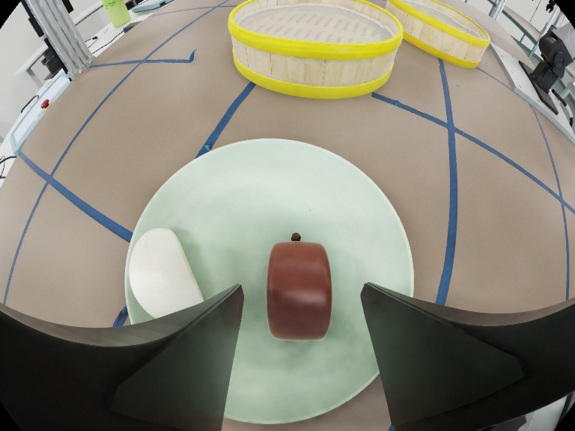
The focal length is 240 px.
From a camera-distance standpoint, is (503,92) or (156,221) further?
(503,92)

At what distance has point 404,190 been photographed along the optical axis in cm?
18.9

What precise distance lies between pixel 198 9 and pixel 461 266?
2.226 feet

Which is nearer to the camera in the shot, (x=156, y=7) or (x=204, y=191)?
(x=204, y=191)

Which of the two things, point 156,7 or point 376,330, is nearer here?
point 376,330

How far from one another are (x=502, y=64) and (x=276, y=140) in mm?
595

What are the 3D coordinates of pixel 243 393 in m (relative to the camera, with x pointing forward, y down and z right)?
(0.121, 0.116, -0.028)

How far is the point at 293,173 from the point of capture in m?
0.182

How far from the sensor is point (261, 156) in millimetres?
180

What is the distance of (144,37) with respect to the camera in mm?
342

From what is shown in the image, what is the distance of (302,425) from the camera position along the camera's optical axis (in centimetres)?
12.3

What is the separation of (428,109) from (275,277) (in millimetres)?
262

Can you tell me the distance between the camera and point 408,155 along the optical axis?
0.203 meters

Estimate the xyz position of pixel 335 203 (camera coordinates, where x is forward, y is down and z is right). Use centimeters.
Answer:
(17.6, -0.9, 3.6)

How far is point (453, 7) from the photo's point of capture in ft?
1.579

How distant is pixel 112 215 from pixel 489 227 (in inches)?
14.60

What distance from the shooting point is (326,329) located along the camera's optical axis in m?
0.120

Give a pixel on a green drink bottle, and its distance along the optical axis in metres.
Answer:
(123,15), 0.574 metres
